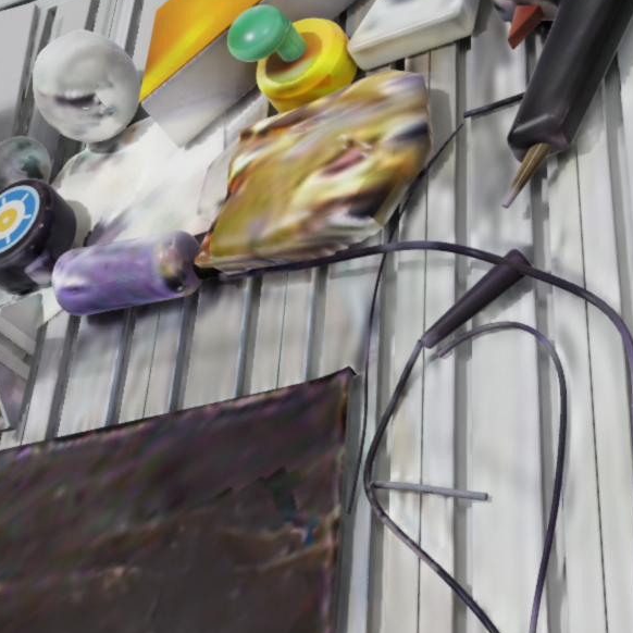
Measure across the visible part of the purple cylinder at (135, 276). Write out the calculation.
True size ≈ 4.0 cm
Opposite edges: (129, 239), (141, 304)
Size in the image = √((141 − 129)² + (304 − 239)²) = 66 px
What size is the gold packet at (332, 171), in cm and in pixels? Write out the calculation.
True size ≈ 13.9 cm
Opposite edges: (210, 221), (432, 132)
Size in the image = √((432 − 210)² + (221 − 132)²) = 239 px
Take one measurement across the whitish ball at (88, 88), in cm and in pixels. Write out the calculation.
True size ≈ 7.3 cm
Opposite edges: (46, 46), (126, 126)
Size in the image = √((126 − 46)² + (126 − 46)²) = 113 px
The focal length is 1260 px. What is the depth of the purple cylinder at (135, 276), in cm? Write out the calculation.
Distance from the camera = focal length × true size / size in the image = 1260 × 4.0 / 66 = 76.4 cm
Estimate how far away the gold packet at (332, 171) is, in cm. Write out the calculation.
Distance from the camera = focal length × true size / size in the image = 1260 × 13.9 / 239 = 73.3 cm
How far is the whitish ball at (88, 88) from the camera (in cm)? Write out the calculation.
Distance from the camera = focal length × true size / size in the image = 1260 × 7.3 / 113 = 81.4 cm
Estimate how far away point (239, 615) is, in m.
0.616
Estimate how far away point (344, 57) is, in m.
0.778
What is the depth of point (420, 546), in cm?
59.5
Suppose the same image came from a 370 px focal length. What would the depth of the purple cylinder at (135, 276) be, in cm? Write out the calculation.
Distance from the camera = focal length × true size / size in the image = 370 × 4.0 / 66 = 22.4 cm
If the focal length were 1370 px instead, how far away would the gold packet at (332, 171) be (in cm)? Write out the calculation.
Distance from the camera = focal length × true size / size in the image = 1370 × 13.9 / 239 = 79.7 cm
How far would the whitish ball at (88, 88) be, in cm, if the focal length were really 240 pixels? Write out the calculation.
Distance from the camera = focal length × true size / size in the image = 240 × 7.3 / 113 = 15.5 cm
